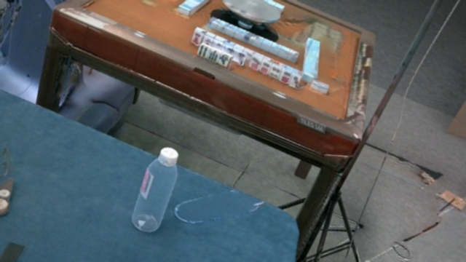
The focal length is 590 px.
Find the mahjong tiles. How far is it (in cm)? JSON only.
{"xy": [223, 62], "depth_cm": 171.6}
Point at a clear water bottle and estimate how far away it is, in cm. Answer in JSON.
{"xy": [151, 201], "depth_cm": 101.8}
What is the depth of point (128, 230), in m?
1.050
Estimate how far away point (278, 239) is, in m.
1.163
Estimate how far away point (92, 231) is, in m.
1.021
